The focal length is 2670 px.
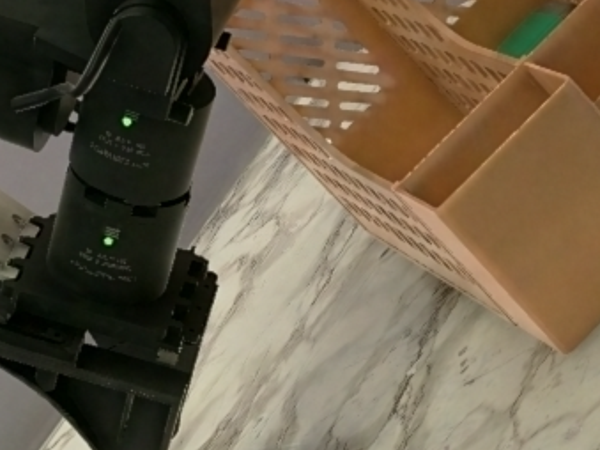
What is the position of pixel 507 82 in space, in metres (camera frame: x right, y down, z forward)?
(0.093, -0.064, 1.199)

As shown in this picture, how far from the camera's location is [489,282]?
117.8 cm

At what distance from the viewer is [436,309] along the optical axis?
1.317 meters

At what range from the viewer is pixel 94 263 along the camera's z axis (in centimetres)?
121.1

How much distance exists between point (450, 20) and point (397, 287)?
32.9cm

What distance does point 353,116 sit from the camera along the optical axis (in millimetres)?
1454

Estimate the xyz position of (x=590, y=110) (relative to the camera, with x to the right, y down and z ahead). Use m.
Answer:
(0.125, -0.049, 1.144)

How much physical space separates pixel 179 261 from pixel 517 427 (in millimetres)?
206

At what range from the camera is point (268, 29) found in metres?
1.434

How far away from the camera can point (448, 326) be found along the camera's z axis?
50.71 inches

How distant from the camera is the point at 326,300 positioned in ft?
4.733

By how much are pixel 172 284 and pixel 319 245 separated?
28.0cm

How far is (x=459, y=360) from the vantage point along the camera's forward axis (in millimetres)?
1247

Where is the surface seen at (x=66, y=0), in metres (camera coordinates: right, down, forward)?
(-0.103, -0.099, 1.186)

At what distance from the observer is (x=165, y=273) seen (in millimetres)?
1231
